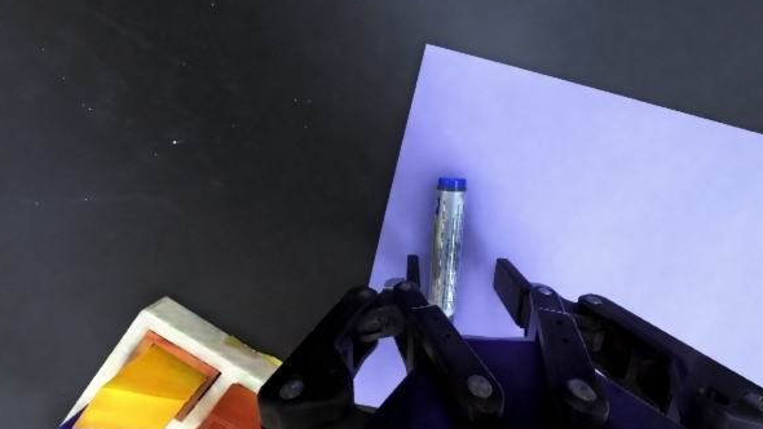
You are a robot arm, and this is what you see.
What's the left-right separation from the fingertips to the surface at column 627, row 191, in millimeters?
right by 113
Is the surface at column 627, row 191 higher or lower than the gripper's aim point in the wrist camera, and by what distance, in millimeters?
up by 49
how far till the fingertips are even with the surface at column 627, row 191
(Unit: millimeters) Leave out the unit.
13
